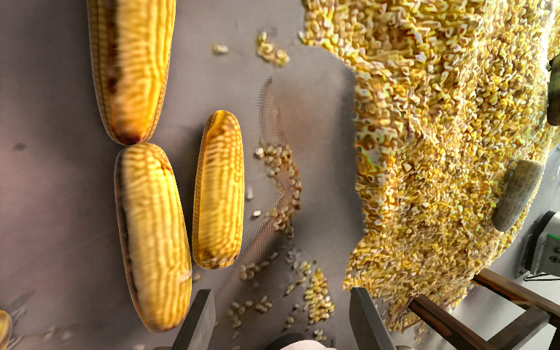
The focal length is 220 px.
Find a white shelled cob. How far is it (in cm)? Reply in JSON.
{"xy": [517, 197], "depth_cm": 38.6}
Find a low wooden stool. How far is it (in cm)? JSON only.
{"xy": [450, 332], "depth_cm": 40.2}
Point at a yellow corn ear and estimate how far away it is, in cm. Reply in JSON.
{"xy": [120, 74], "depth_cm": 16.0}
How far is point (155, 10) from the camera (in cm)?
15.9
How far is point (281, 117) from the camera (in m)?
0.269
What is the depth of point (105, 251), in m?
0.223
